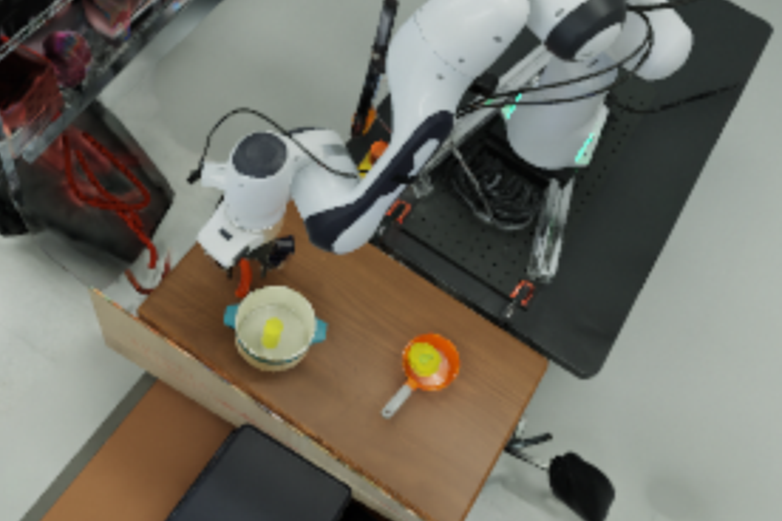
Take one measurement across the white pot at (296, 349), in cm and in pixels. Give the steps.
True size ~ 13.3 cm
Edges: (238, 349), (311, 305)
Size in pixels = sqrt((311 - 238)**2 + (349 - 305)**2) = 85 px
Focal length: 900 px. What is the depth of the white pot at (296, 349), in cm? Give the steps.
Depth = focal length * true size / size in pixels = 900 * 13.3 / 85 = 140.8 cm
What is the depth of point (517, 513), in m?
1.907
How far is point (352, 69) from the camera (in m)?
2.504
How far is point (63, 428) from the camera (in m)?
1.867
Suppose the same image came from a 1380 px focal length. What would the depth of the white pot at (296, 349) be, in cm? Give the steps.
Depth = focal length * true size / size in pixels = 1380 * 13.3 / 85 = 215.9 cm
